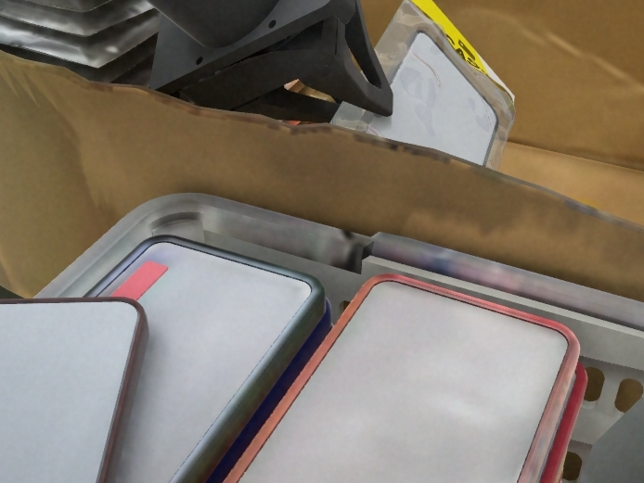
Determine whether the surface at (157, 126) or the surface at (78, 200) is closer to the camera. the surface at (157, 126)
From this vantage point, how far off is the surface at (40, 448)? approx. 230 mm
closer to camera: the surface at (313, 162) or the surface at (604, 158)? the surface at (313, 162)
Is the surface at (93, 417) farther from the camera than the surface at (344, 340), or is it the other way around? the surface at (344, 340)
